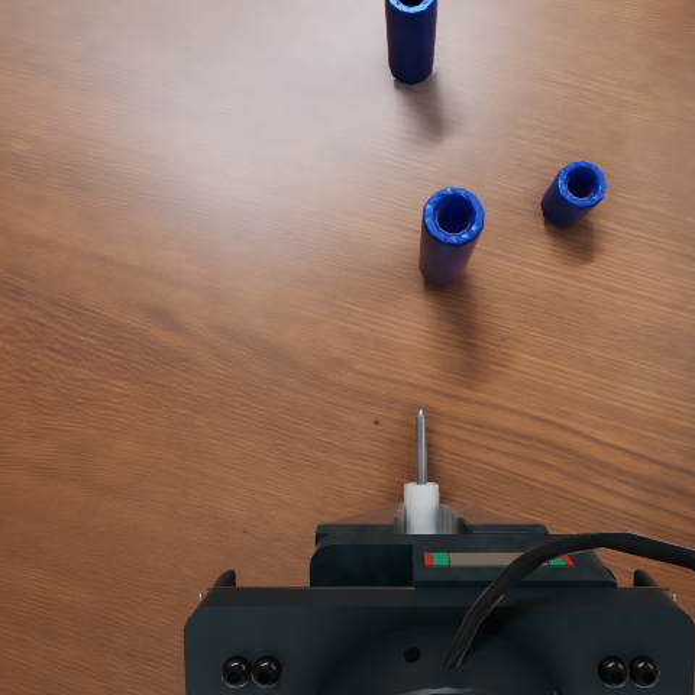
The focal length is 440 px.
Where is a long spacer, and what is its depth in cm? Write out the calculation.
Location: (443, 238)
Opposite edges: (421, 234), (479, 239)
Apparent size = √((479 - 421)² + (239 - 234)²) = 58 px
Real size ≈ 2.1 cm
Depth = focal length × real size / apparent size = 440 × 2.1 / 58 = 15.9 cm
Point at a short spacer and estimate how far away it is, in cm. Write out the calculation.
Location: (558, 206)
Opposite edges: (555, 176), (590, 212)
Apparent size = √((590 - 555)² + (212 - 176)²) = 50 px
Real size ≈ 2.2 cm
Depth = focal length × real size / apparent size = 440 × 2.2 / 50 = 19.4 cm
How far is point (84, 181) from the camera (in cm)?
21.7
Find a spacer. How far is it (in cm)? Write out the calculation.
Location: (411, 20)
Opposite edges: (386, 42), (435, 42)
Apparent size = 435 - 386 = 49 px
Real size ≈ 2.2 cm
Depth = focal length × real size / apparent size = 440 × 2.2 / 49 = 19.8 cm
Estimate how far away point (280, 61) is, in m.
0.22
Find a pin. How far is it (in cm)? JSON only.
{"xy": [422, 490], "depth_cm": 18.2}
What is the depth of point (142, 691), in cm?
19.2
